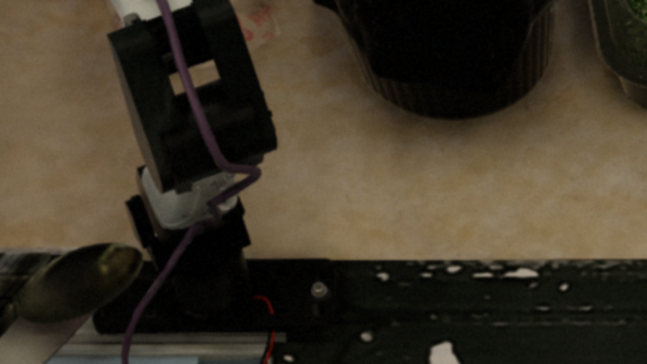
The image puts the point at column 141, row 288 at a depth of 2.29 meters.
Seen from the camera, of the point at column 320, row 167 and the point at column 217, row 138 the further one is the point at column 320, row 167.
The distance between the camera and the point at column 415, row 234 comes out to 2.32 meters.
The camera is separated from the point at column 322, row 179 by 2.37 meters.
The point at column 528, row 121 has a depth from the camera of 2.39 meters.
